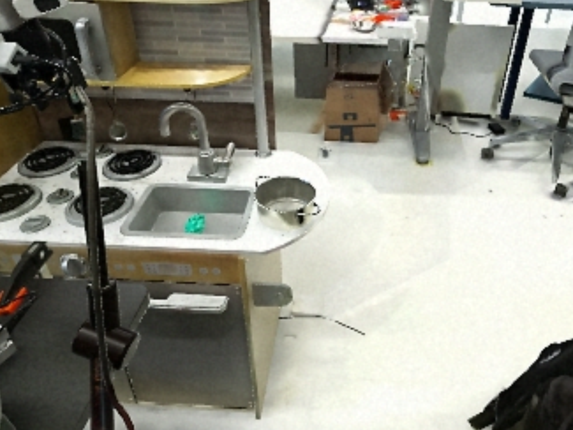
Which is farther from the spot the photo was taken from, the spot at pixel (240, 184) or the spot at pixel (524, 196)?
The spot at pixel (524, 196)
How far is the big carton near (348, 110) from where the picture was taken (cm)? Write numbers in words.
Two hundred twenty-nine centimetres
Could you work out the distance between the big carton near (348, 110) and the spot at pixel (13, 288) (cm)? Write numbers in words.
One hundred eighty-five centimetres
